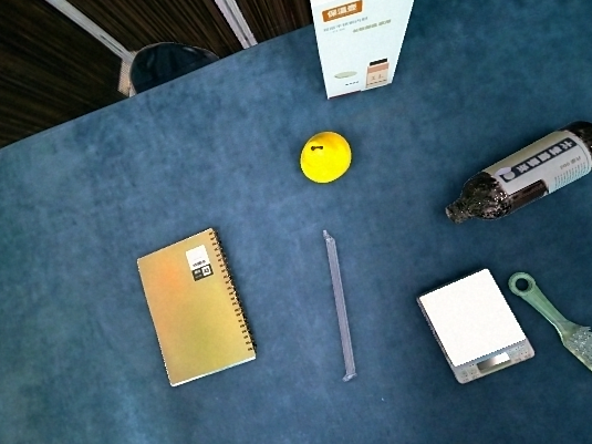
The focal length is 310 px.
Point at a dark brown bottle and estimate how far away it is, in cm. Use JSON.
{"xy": [558, 164], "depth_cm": 37.8}
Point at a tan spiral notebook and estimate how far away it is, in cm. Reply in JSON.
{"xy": [182, 272], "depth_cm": 51.2}
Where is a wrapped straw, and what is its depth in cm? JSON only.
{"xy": [341, 303], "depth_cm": 46.0}
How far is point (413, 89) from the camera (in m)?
0.485
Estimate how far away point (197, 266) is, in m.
0.506
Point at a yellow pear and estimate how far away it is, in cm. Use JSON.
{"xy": [324, 152], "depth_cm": 41.8}
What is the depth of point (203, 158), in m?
0.538
